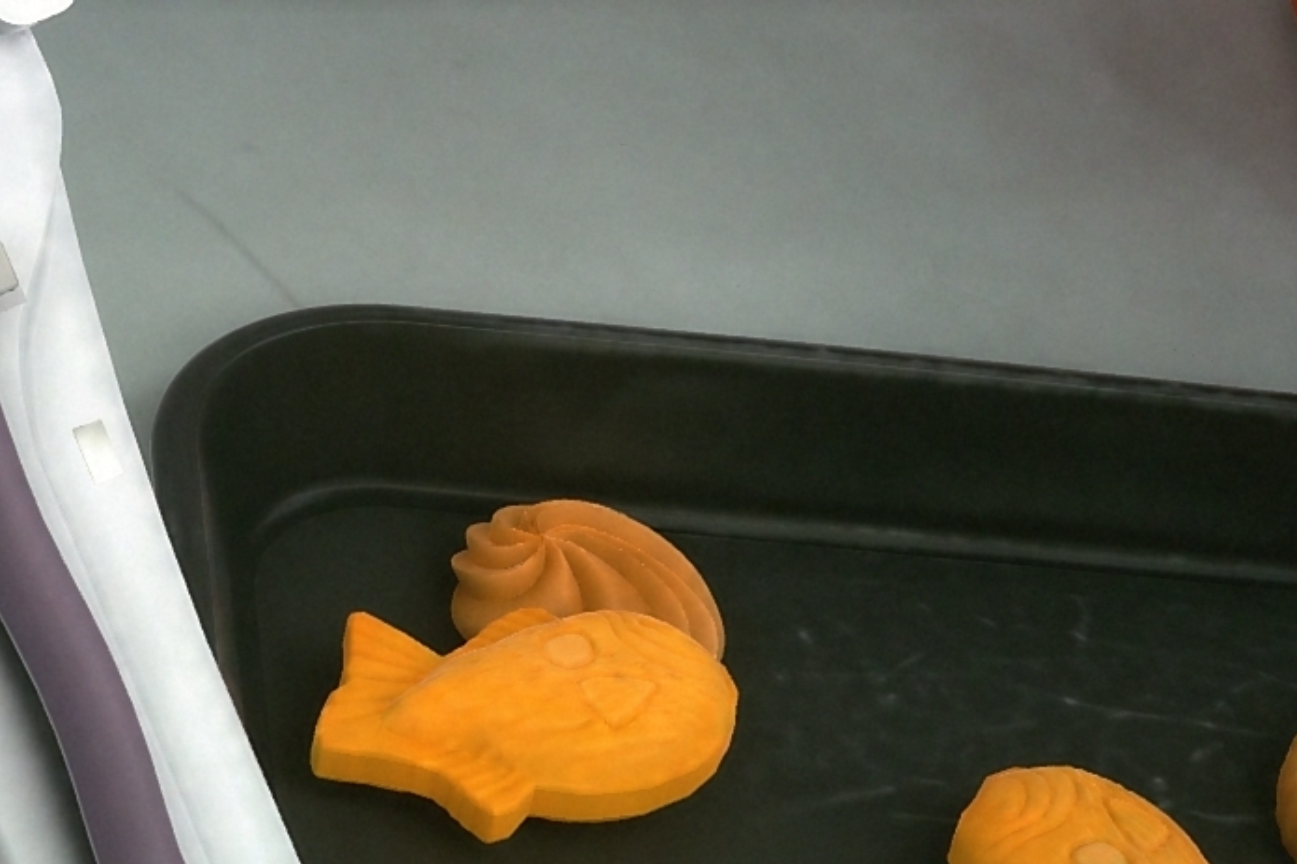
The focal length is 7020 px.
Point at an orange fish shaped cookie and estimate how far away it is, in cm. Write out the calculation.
Position in the image: (547, 719)
Opposite edges: (317, 725), (734, 725)
Apparent span = 734 - 317 = 417 px
Physical span ≈ 5.9 cm
Distance = focal length * physical span / apparent span = 7020 * 5.9 / 417 = 99.3 cm
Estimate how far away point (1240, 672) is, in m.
1.04
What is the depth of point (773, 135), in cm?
113.1
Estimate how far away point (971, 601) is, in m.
1.04
